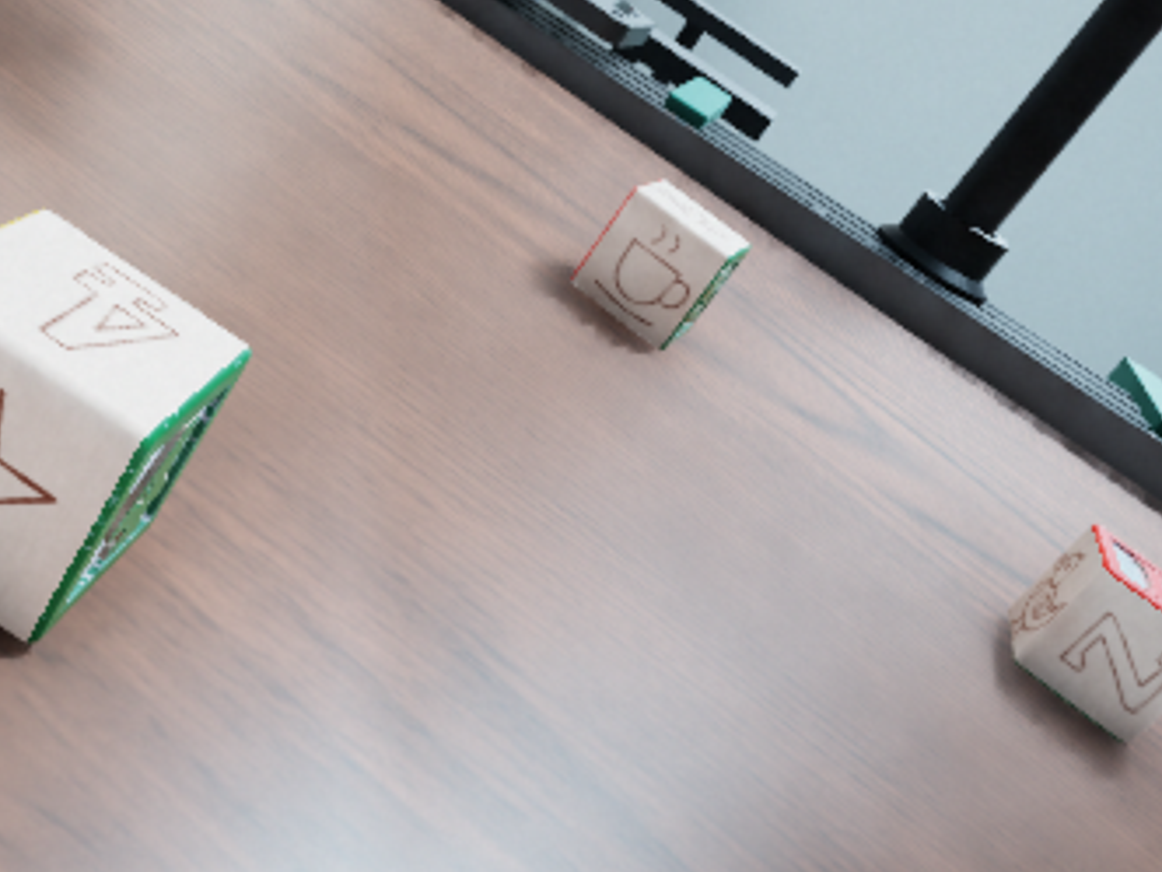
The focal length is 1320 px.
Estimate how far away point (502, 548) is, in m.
0.214
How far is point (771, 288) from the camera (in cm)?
46.3
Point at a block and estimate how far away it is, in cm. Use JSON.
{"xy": [670, 281], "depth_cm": 33.3}
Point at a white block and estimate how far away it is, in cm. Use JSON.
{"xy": [15, 407], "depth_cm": 13.1}
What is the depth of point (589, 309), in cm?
33.6
